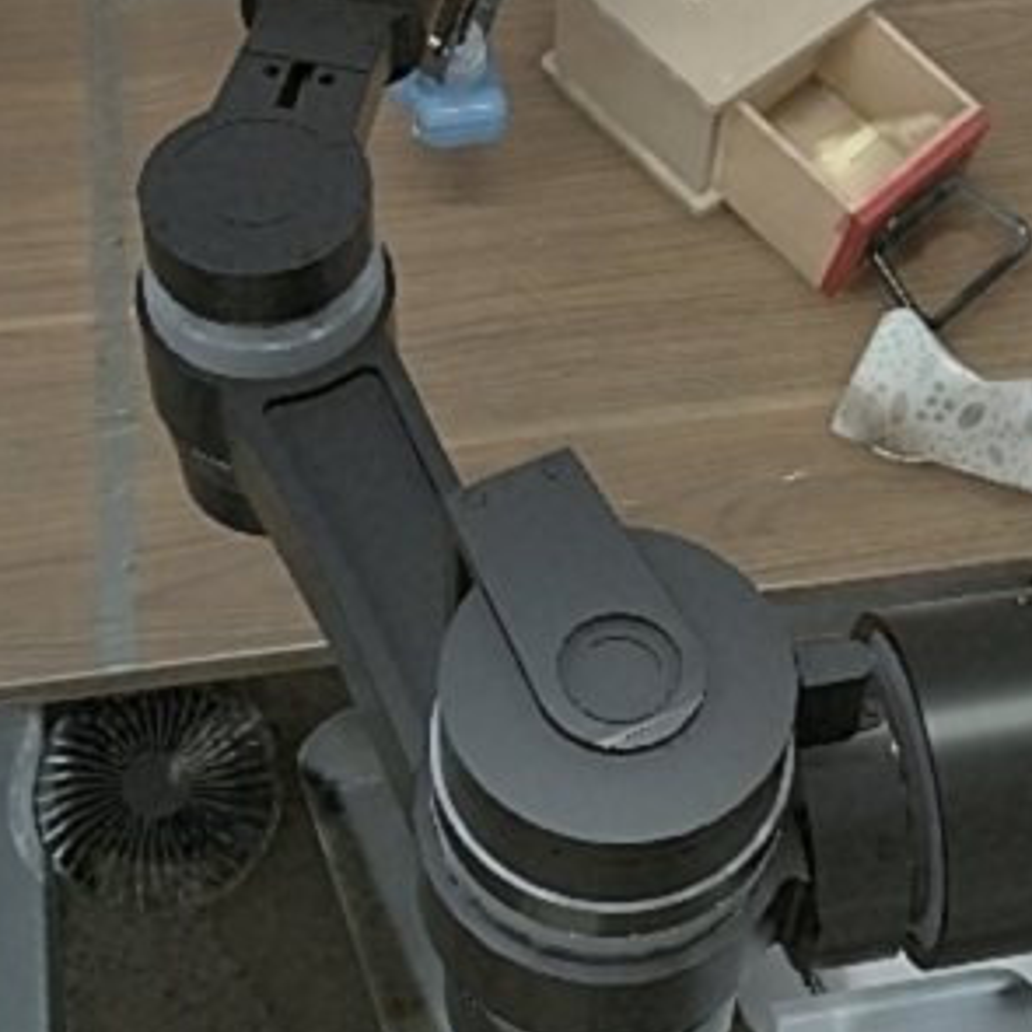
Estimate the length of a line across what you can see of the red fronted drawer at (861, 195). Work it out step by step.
Actual size ≈ 14.1 cm
Edge pixels: (795, 265), (961, 90)
Size in the image = √((961 - 795)² + (265 - 90)²) = 241 px
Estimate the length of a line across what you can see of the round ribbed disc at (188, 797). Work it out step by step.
Actual size ≈ 20.6 cm
Edge pixels: (35, 818), (282, 785)
Size in the image = √((282 - 35)² + (818 - 785)²) = 249 px
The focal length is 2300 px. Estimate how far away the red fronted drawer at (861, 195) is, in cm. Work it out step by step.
Distance = focal length × actual size / size in the image = 2300 × 14.1 / 241 = 134.6 cm
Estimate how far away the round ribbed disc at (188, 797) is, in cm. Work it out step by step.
Distance = focal length × actual size / size in the image = 2300 × 20.6 / 249 = 190.3 cm
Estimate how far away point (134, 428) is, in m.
1.264
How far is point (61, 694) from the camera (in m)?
1.189
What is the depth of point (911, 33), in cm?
148.0
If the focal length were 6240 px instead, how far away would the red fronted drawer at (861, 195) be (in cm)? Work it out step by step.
Distance = focal length × actual size / size in the image = 6240 × 14.1 / 241 = 365.1 cm
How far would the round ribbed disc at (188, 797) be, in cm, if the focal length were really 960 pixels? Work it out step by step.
Distance = focal length × actual size / size in the image = 960 × 20.6 / 249 = 79.4 cm
